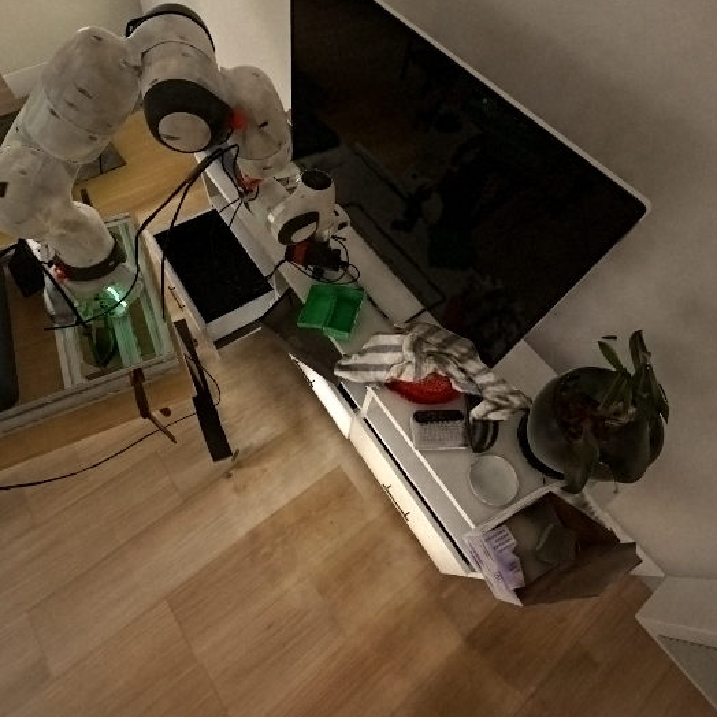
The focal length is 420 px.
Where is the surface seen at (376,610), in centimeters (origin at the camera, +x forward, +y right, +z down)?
(144.3, 5.4, 83.5)

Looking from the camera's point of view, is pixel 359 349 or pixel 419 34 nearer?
pixel 419 34

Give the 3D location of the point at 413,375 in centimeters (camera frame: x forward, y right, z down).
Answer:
(103.6, 13.0, 3.9)

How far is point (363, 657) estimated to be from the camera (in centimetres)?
138.5

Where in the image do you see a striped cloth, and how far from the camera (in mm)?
[501,401], 1050 mm

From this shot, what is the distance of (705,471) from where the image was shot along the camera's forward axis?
3.633 feet

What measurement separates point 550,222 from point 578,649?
1439 millimetres

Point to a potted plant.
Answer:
(613, 441)

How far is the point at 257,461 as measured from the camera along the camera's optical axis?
1.595 m

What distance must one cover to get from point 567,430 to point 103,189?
2362mm

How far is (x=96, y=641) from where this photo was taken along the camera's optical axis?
1.308 m

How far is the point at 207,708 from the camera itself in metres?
1.280

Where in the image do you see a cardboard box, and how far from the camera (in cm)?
(568, 541), 89.6 cm

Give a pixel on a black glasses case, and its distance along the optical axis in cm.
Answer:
(479, 433), 103.2 cm

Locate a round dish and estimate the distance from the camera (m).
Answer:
[496, 489], 1.036 m

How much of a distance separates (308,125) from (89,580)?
1622 millimetres

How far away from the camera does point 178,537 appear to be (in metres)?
1.457

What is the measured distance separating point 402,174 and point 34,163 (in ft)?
2.390

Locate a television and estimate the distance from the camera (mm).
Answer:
(456,185), 869 mm

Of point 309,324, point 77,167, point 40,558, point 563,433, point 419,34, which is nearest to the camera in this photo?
point 77,167

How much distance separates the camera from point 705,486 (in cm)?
113.4

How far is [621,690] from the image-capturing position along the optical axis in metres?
1.441

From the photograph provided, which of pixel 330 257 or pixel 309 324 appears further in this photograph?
pixel 309 324
